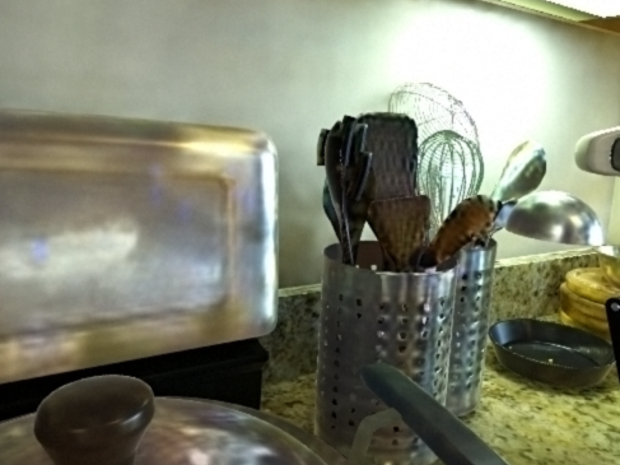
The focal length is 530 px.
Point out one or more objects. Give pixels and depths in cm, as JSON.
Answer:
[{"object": "wooden spoon", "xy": [458, 222], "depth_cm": 48.3}, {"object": "black small skillet", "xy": [546, 353], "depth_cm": 71.3}, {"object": "silver ladle", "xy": [537, 215], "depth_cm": 46.7}, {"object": "dark utensil", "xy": [339, 139], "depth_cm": 34.9}]

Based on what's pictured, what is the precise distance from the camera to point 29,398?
0.384m

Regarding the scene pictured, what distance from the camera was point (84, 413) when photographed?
0.707 ft

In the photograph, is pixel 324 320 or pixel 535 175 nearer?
pixel 324 320

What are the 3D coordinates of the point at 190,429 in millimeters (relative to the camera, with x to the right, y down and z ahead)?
(-61, 102, 285)

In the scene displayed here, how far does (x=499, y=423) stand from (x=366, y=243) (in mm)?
232

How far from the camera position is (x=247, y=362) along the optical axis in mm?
463

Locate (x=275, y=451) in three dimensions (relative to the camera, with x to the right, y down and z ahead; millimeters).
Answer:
(-17, 112, 281)

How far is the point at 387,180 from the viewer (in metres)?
0.507

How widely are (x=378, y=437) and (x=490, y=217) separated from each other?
0.218 metres

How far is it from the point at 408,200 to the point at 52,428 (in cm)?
33.8

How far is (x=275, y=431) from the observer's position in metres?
0.310

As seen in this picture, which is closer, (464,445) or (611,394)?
(464,445)

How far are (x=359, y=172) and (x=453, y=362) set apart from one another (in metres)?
0.256

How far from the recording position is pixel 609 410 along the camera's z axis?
0.578 metres

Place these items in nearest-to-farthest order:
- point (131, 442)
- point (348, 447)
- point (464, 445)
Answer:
point (131, 442) → point (464, 445) → point (348, 447)

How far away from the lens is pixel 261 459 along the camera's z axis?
0.883 feet

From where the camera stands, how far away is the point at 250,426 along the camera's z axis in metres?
0.304
